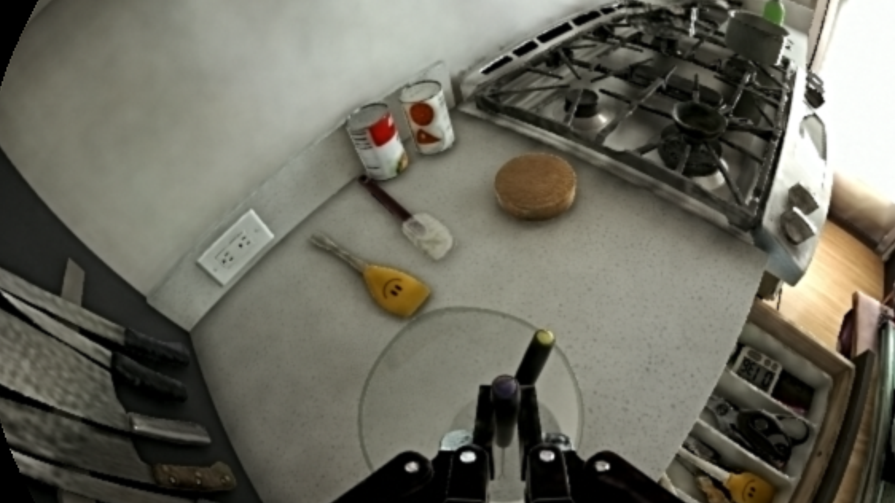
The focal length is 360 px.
With 20 cm more along my pointing direction, would I still be short of the light brown round disc located at (545, 194)?
[A] No [B] Yes
B
right of the claw: the light brown round disc located at (545, 194)?
[A] No [B] Yes
B
Estimate the distance from the fingertips to the boning knife located at (109, 358).
[A] 40.7 cm [B] 130.0 cm [C] 72.8 cm [D] 232.3 cm
A
In the wrist camera's image, what's the vertical gap between the light brown round disc located at (545, 194) and the gripper's pointing direction?
[A] 4.8 cm down [B] 4.8 cm up
B
